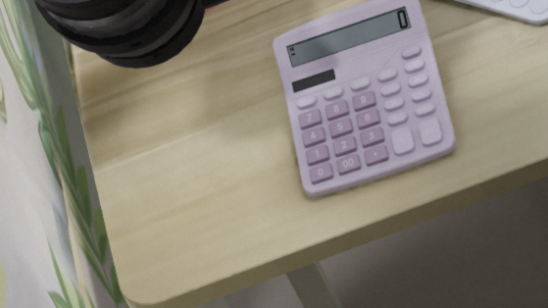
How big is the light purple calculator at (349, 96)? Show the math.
True span ≈ 11.8 cm
Opposite edges: (288, 112), (439, 74)
Apparent span = sqrt((439 - 288)^2 + (112 - 74)^2) = 156 px
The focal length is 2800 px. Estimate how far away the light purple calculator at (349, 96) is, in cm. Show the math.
Distance = focal length * true span / apparent span = 2800 * 11.8 / 156 = 211.8 cm
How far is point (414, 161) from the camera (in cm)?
205.2
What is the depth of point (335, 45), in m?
2.13
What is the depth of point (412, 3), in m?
2.12
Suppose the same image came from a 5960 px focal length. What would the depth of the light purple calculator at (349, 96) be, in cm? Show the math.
Distance = focal length * true span / apparent span = 5960 * 11.8 / 156 = 450.8 cm
